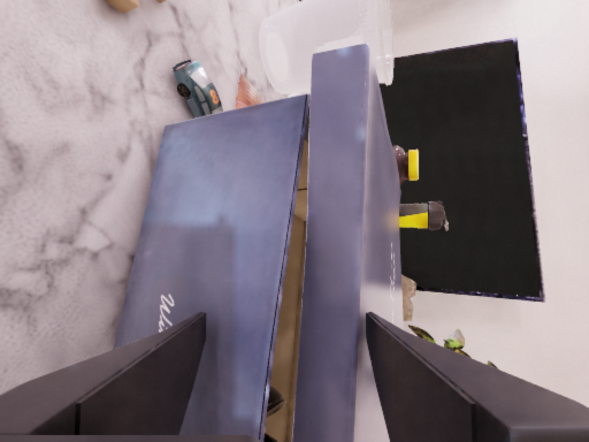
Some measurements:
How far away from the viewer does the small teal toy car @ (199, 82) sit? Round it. 22 cm
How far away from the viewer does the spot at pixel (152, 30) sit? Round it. 20 cm
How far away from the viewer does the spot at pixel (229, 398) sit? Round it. 12 cm
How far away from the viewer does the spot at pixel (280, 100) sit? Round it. 16 cm
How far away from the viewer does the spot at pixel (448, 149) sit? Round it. 101 cm
